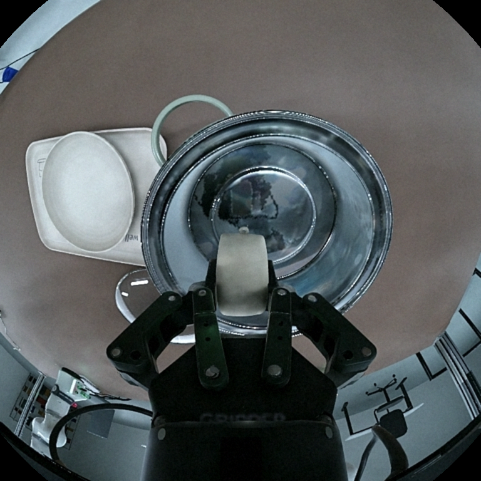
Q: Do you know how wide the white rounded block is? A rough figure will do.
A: 3cm
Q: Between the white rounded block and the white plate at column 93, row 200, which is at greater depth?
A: the white plate
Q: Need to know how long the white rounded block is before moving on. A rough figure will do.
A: 6cm
